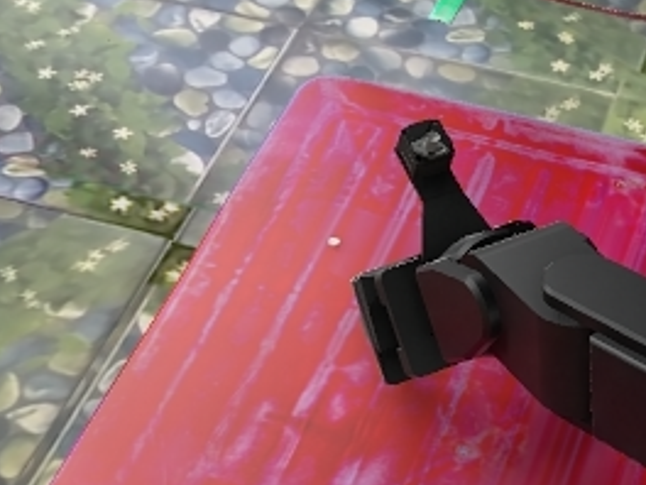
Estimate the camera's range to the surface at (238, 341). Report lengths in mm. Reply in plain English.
From the lens, the surface at (238, 341) is about 1110 millimeters away.
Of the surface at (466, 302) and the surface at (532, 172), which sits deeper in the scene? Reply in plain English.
Of the surface at (466, 302) and the surface at (532, 172), the one farther from the camera is the surface at (532, 172).
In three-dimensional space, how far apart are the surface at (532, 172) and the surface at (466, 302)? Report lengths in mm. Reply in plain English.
The estimated distance from the surface at (466, 302) to the surface at (532, 172) is 304 millimeters.
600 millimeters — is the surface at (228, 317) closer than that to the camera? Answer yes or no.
no
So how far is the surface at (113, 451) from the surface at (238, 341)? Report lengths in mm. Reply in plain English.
The surface at (238, 341) lies at a distance from the surface at (113, 451) of about 111 millimeters.
